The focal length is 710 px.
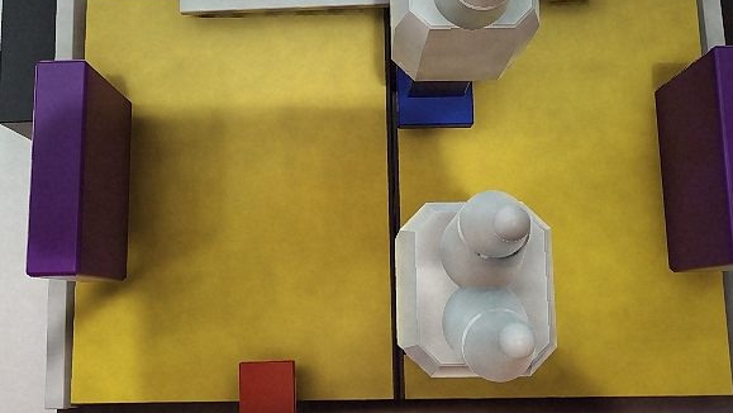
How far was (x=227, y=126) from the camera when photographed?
15.5 centimetres

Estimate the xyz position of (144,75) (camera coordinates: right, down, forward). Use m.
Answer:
(-0.049, -0.029, 0.156)

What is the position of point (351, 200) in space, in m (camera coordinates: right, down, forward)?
(-0.003, -0.001, 0.153)

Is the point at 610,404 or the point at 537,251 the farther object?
the point at 610,404

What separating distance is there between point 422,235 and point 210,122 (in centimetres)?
7.3

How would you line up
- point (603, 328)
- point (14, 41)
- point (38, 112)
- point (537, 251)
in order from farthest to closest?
point (14, 41), point (603, 328), point (38, 112), point (537, 251)

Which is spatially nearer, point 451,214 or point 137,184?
point 451,214

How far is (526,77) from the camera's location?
0.515 ft

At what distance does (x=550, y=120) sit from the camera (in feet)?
0.511

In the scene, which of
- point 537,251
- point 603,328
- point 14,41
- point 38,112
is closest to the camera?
point 537,251

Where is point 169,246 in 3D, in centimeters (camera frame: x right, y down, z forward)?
(-4.2, 0.8, 15.1)

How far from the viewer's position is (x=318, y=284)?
0.150 metres

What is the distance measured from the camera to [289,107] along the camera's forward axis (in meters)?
0.156

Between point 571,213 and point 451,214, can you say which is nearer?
point 451,214

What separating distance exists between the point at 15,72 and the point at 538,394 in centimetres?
14.7

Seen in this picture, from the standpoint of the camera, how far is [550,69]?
6.19 inches

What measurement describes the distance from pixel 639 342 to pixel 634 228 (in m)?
0.024

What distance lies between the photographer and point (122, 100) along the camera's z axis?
0.488 ft

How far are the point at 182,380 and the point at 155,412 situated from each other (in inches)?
0.53

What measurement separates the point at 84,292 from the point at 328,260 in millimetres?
52

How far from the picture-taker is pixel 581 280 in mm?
151

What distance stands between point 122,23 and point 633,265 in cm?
12.3

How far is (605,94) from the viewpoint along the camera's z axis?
0.157 metres
